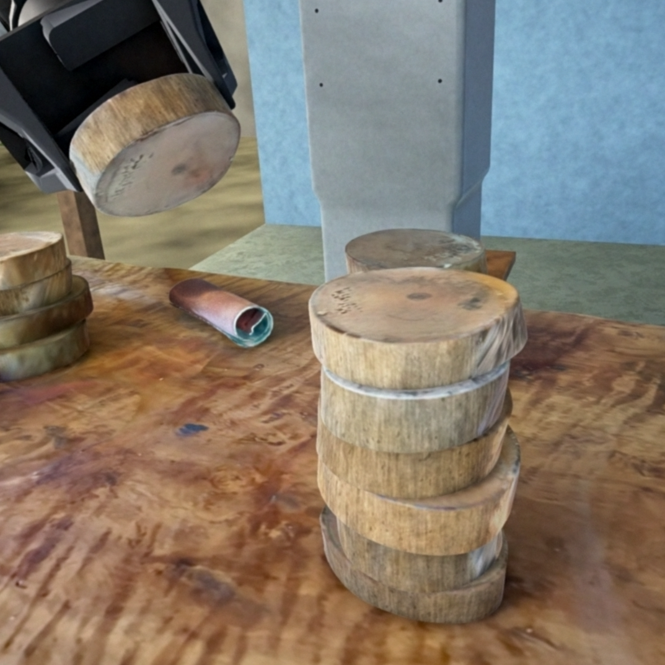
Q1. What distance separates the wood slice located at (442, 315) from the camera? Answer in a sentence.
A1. From where the picture was taken, the wood slice located at (442, 315) is about 22.2 cm away.

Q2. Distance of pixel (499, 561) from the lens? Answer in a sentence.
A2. From where the picture was taken, pixel (499, 561) is about 25.2 cm away.

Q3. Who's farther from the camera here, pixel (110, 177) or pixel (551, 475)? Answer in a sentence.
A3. Of pixel (110, 177) and pixel (551, 475), the one farther from the camera is pixel (551, 475).

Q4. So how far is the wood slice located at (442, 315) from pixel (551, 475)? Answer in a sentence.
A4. The distance separating the wood slice located at (442, 315) and pixel (551, 475) is roughly 14.3 cm.

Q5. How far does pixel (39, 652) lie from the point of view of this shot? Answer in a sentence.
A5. From the viewpoint of this photo, pixel (39, 652) is 24.7 cm away.

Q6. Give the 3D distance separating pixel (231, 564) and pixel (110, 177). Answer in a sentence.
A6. The straight-line distance between pixel (231, 564) and pixel (110, 177) is 16.6 cm.

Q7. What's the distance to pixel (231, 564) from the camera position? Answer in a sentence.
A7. The z-distance from the camera to pixel (231, 564) is 28.2 cm.

